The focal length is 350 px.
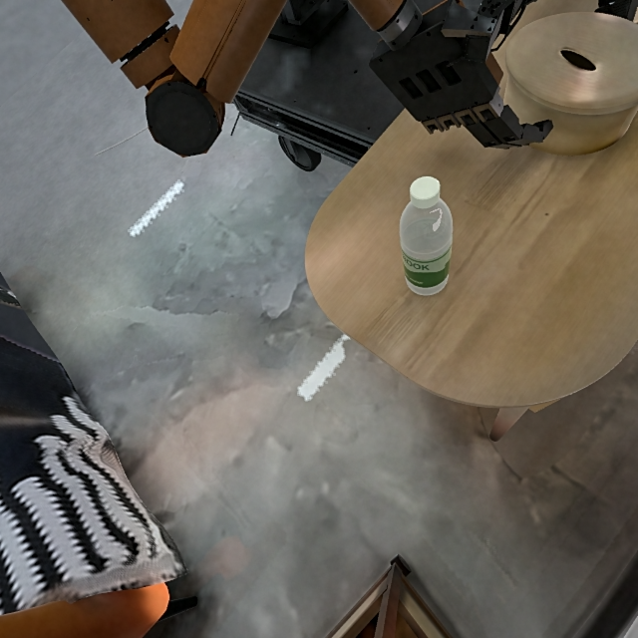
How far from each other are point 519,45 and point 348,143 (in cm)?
47.4

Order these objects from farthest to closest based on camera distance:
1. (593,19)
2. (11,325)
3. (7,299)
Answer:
(7,299) → (11,325) → (593,19)

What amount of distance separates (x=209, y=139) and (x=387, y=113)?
0.463 meters

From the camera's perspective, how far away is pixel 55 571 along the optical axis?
63.0cm

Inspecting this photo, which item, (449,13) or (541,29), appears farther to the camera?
(541,29)

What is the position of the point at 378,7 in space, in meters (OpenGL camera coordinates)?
(0.064, 0.334, -0.379)

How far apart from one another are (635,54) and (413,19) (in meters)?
0.337

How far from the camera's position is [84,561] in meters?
0.657

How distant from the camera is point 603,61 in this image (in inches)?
19.61

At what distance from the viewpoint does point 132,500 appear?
0.855m

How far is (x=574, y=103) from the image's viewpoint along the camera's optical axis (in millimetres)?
475

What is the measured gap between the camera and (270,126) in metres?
1.057

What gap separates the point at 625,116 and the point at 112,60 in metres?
0.695

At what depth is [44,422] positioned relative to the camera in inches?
34.33

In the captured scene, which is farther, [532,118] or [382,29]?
[532,118]

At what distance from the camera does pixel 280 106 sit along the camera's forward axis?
36.52 inches

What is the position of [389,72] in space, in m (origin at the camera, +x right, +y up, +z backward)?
(0.093, 0.326, -0.467)

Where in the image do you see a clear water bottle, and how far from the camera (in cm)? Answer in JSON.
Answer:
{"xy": [428, 244], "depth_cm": 40.5}
